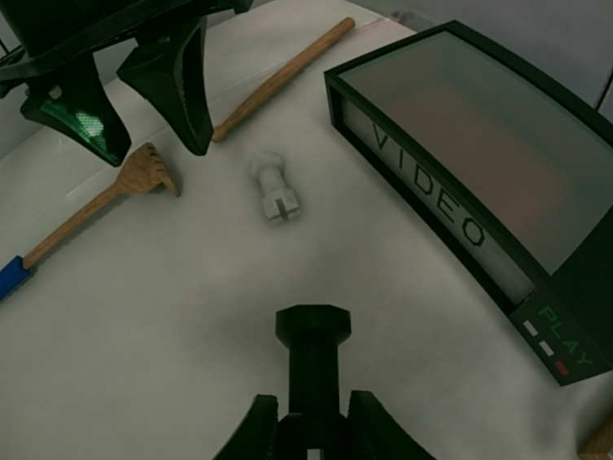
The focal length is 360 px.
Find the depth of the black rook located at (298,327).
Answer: about 9.5cm
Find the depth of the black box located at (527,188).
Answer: about 15.6cm
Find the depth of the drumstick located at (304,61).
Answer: about 29.9cm
